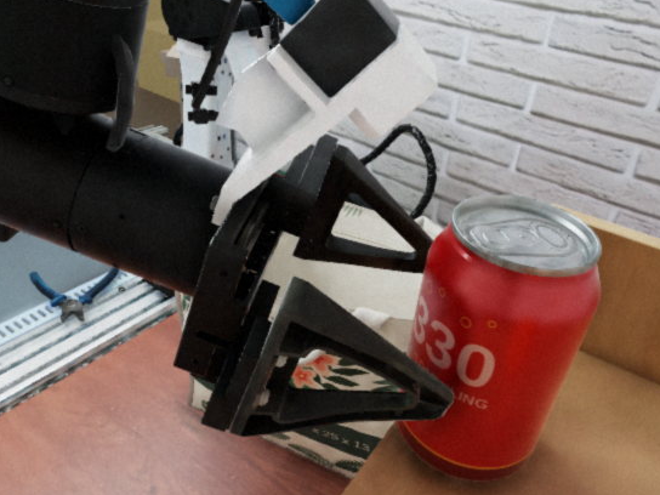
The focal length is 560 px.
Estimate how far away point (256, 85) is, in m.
0.199
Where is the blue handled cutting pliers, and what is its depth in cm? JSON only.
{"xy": [77, 311], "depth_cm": 77.4}
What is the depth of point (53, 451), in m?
0.601
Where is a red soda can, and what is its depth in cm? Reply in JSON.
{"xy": [496, 282], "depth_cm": 19.0}
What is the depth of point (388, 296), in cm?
63.6
